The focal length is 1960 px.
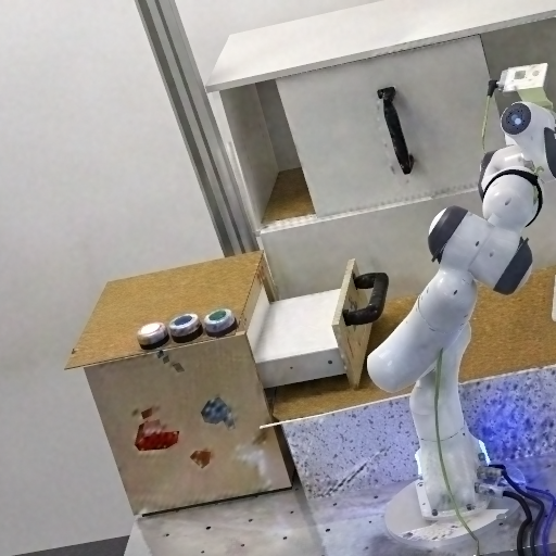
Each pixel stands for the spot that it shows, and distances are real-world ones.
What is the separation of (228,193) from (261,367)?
0.470 metres

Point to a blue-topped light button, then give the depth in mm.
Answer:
(181, 331), 4331 mm

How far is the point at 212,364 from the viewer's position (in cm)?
434.9

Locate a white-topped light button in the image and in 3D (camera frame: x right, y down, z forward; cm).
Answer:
[148, 336], at (-28.8, 12.9, 435.1)

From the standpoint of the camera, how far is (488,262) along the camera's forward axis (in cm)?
383.9

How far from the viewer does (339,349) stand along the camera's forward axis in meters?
4.335

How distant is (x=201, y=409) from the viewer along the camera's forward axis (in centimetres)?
440.8

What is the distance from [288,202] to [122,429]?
0.735 meters

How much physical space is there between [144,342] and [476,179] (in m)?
0.868

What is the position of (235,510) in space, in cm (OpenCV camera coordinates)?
(-9.8, 53.2, 446.8)

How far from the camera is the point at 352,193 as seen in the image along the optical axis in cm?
462.3

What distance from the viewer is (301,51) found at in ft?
15.007

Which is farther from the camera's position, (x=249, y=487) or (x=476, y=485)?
(x=249, y=487)

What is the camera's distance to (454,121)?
4500 millimetres

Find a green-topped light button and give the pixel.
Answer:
[226,324]

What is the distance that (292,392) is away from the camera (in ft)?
14.612

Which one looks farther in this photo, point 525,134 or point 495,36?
point 495,36

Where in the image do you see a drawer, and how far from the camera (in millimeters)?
(293, 353), 4385 millimeters

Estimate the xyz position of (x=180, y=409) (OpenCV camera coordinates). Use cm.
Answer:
(-21.9, 29.8, 441.6)

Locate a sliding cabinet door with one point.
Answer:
(433, 89)

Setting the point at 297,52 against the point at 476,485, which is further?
the point at 297,52

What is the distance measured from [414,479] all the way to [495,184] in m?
0.791
